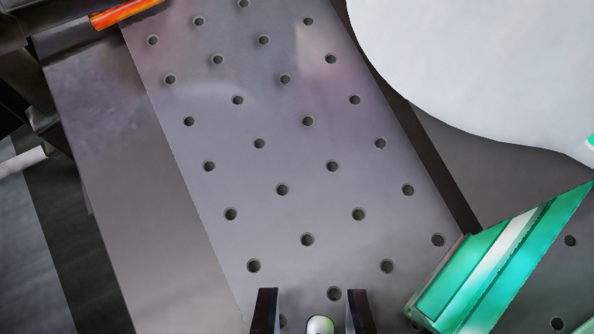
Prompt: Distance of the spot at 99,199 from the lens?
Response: 0.227 metres

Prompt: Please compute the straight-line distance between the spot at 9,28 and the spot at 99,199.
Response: 0.088 metres

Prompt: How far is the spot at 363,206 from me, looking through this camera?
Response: 0.211 metres

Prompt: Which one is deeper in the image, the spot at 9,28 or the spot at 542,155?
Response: The spot at 9,28

